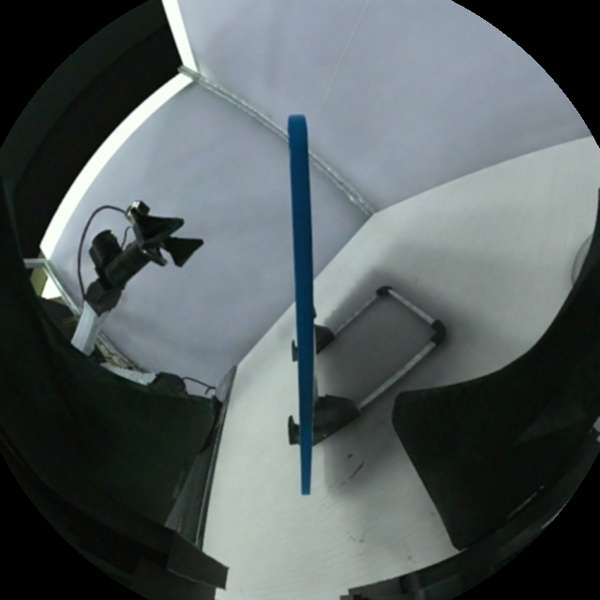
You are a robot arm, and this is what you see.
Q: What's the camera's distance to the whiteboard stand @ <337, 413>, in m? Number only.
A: 0.175
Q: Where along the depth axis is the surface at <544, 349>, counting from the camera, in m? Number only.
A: 0.027
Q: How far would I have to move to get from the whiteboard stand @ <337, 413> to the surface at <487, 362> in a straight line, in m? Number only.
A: 0.124
